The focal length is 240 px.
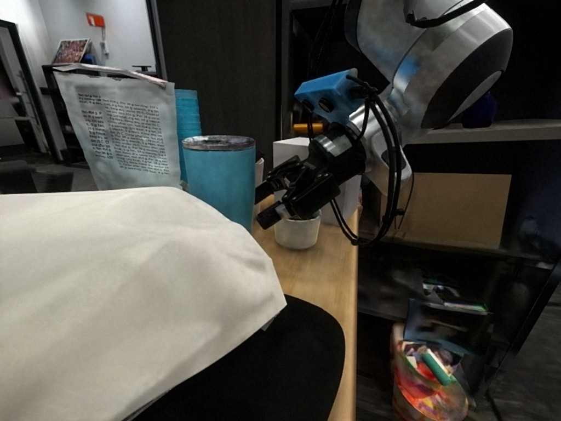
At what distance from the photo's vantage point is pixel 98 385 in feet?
0.314

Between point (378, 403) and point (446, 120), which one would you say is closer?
point (446, 120)

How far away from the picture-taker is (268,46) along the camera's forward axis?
0.796 meters

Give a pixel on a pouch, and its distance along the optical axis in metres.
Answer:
(112, 120), 0.481 metres

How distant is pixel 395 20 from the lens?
9.35 inches

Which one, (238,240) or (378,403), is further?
(378,403)

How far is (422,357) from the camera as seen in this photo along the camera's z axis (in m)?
0.881

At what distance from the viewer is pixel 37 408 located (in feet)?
0.277

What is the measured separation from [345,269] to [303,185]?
0.143 metres

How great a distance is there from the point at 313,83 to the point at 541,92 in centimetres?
122.5

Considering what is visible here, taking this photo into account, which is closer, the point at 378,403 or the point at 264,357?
the point at 264,357

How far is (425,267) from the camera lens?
1.050 meters

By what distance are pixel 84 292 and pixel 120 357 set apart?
0.116 feet

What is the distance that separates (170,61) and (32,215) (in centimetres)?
86.1

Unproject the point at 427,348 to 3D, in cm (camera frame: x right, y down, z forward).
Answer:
(57.7, 54.3, 94.4)

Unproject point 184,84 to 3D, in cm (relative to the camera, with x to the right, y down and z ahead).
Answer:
(-33.8, -44.3, 84.5)

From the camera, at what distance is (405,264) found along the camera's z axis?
137.8 centimetres

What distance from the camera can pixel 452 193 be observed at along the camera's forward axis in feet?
2.793
